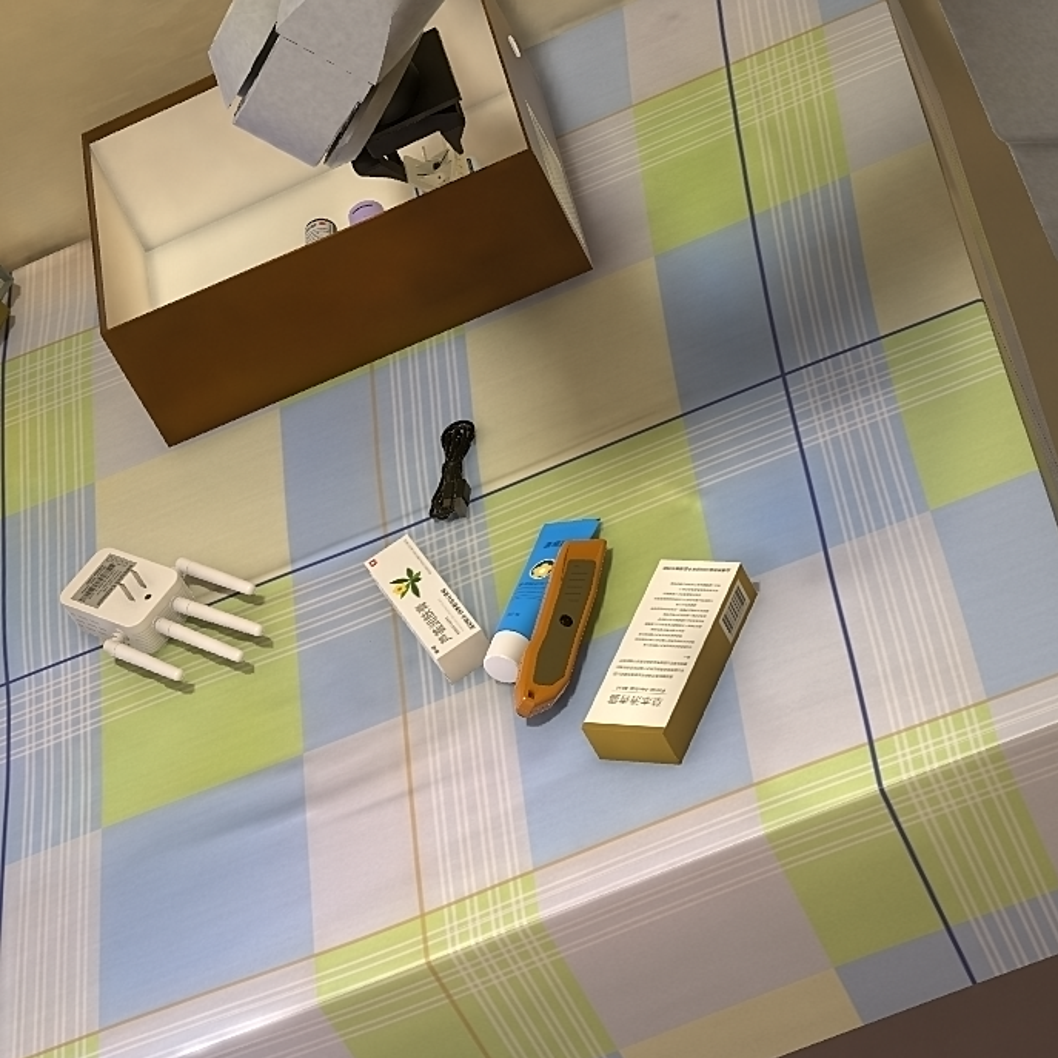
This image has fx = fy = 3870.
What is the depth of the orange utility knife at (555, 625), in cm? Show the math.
Actual size ~ 3.2 cm
Edge pixels: (535, 619), (583, 634)
Size in the image = sqrt((583 - 535)**2 + (634 - 619)**2) = 50 px
Distance from the camera = focal length * actual size / size in the image = 3870 * 3.2 / 50 = 247.7 cm
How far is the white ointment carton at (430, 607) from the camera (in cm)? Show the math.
Actual size ~ 3.7 cm
Edge pixels: (407, 625), (452, 591)
Size in the image = sqrt((452 - 407)**2 + (625 - 591)**2) = 56 px
Distance from the camera = focal length * actual size / size in the image = 3870 * 3.7 / 56 = 255.7 cm
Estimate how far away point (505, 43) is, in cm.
287.7
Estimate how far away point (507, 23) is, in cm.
295.1
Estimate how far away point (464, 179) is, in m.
2.730
